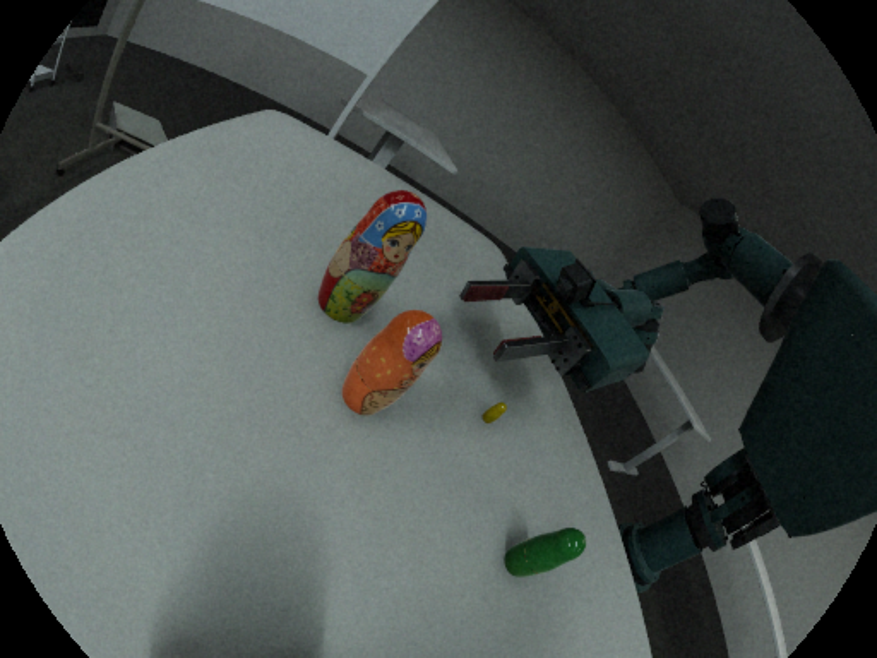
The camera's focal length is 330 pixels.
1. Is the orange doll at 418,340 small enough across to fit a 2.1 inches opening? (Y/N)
Y
